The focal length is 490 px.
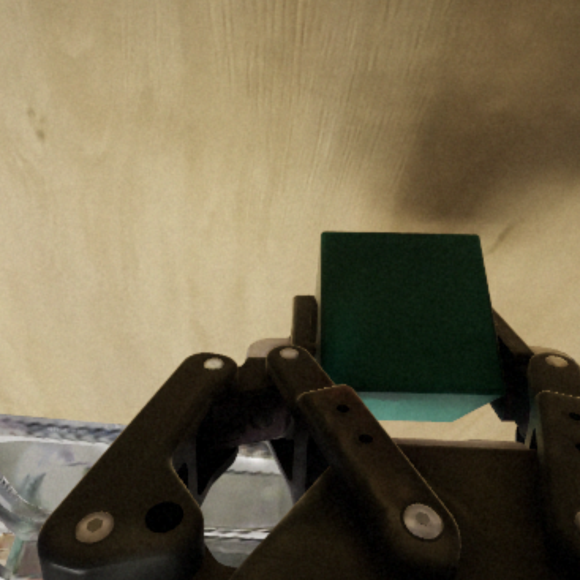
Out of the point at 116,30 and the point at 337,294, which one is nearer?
the point at 337,294

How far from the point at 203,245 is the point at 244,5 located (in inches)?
5.35

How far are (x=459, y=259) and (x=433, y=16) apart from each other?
0.325 feet

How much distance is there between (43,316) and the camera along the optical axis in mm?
343

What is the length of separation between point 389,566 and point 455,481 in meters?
0.023

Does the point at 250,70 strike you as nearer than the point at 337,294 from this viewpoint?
No

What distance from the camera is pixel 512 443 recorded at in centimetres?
10.0

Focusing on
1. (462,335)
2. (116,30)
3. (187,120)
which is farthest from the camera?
(187,120)

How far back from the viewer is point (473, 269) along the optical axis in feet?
0.480

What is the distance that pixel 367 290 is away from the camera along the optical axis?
14.4cm

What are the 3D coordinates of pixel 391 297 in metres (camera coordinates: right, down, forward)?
(0.030, 0.002, 0.143)

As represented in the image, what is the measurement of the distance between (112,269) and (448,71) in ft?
0.714

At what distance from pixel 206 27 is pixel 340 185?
3.80 inches

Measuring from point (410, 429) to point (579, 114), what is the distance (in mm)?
334

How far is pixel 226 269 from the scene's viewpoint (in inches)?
11.69

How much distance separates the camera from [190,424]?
100 millimetres

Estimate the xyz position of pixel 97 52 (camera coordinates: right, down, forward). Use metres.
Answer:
(-0.079, -0.097, 0.194)

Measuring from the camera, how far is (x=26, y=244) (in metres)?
0.286

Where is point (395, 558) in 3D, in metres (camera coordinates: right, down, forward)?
(0.015, 0.037, 0.071)

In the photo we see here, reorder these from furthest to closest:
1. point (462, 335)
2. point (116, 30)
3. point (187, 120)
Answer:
point (187, 120) > point (116, 30) > point (462, 335)

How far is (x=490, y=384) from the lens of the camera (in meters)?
0.133

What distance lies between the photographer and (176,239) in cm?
27.8
